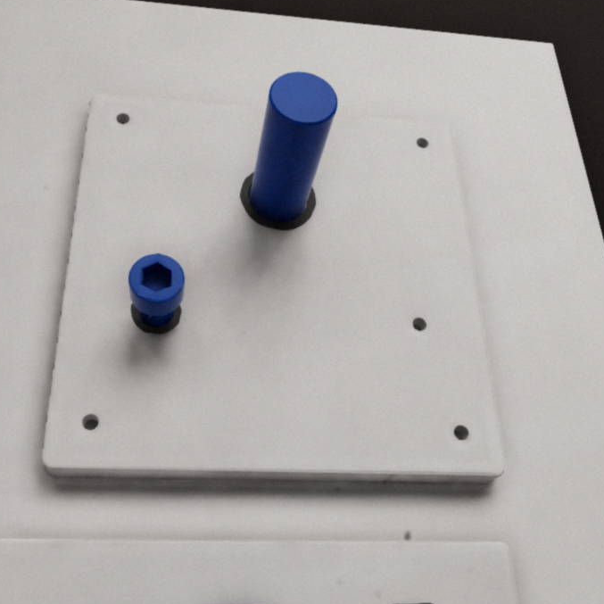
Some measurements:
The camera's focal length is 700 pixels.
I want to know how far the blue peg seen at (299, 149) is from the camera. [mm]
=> About 166 mm
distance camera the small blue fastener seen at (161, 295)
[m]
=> About 0.157 m
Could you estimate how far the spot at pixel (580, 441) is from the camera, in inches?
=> About 7.5 in
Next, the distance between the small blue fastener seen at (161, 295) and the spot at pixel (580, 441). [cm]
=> About 11.7 cm
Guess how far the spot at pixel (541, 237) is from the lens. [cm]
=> About 21.8 cm
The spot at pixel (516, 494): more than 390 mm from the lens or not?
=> No
